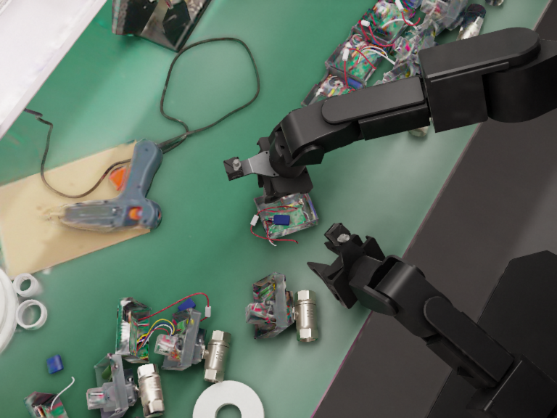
distance camera to the grey valve housing located at x=270, y=298: 4 feet
the valve assembly located at x=117, y=384 distance from viewpoint: 4 feet
spatial distance the grey valve housing located at x=270, y=298 to the valve assembly located at x=117, y=384: 1 foot
